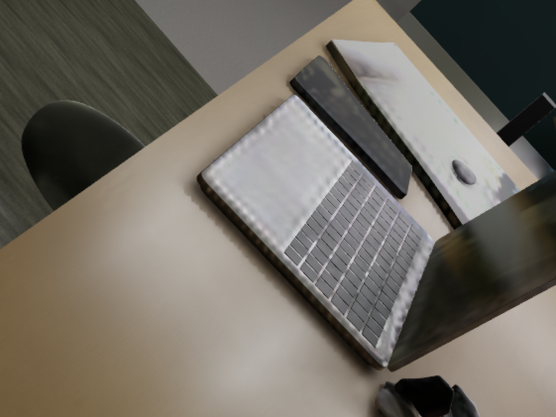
Relative to the camera, the open laptop @ (x=375, y=240) sits at a depth of 40.1 inches.
From the viewpoint of this photo, point (x=416, y=175) is 50.0 inches away.
The distance from the camera to point (x=335, y=188) comes out to 40.5 inches.
The camera depth at point (x=408, y=254) is 41.5 inches.
Seen from the camera, point (x=238, y=138) lies at a depth of 38.3 inches.
The segment joining point (x=393, y=231) and point (x=416, y=175) has a length of 8.6 inches.
Measured from the camera, point (x=492, y=235) is 39.8 inches away.
The z-distance from the camera to point (x=393, y=231) is 42.0 inches.
